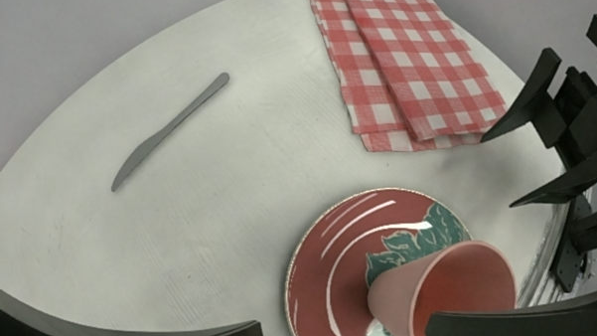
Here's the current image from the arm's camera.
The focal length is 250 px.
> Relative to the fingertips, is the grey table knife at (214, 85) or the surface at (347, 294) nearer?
the surface at (347, 294)
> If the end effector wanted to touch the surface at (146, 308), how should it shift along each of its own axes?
left 19.7 cm, down 12.8 cm, forward 9.8 cm
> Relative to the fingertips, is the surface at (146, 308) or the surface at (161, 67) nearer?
the surface at (146, 308)
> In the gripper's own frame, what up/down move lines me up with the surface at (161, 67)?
up 14.6 cm
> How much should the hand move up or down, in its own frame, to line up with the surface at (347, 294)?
down 10.5 cm
